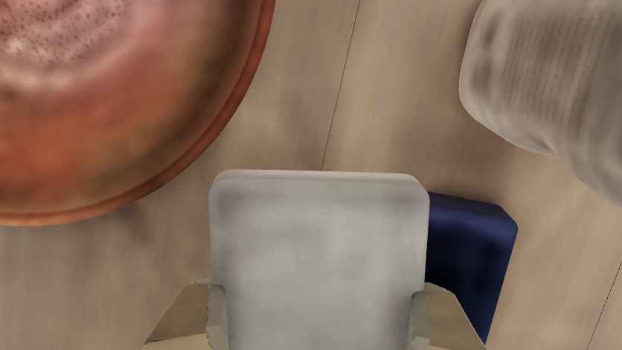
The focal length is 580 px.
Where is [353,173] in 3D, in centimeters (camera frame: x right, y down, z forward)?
(1.2, 0.0, 17.0)

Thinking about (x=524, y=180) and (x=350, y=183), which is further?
(x=524, y=180)

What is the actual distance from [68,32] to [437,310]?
19.7cm

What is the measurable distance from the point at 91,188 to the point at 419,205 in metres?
0.15

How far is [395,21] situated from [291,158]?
0.08m

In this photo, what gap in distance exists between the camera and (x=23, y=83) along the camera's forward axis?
0.26 m

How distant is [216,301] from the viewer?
0.506 ft

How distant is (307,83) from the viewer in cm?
26.8

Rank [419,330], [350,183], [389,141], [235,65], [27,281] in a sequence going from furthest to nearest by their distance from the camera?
[27,281] → [389,141] → [235,65] → [350,183] → [419,330]

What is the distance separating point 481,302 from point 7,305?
9.39 inches

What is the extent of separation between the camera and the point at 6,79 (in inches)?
10.21

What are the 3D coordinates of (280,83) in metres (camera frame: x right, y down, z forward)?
(-0.014, -0.042, 0.268)

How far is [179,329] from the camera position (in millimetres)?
137

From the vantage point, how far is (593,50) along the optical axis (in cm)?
14.2

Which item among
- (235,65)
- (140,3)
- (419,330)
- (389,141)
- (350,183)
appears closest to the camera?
(419,330)

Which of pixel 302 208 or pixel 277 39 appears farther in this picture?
pixel 277 39

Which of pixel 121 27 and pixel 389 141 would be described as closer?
pixel 121 27

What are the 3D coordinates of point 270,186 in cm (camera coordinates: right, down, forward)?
(-1.1, 0.3, 16.1)

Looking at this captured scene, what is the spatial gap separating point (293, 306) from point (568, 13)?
0.367ft

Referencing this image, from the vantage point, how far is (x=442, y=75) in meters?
0.27

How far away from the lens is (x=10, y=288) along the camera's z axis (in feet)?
0.98

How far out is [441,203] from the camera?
26.1 centimetres

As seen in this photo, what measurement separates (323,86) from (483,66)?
0.245 ft
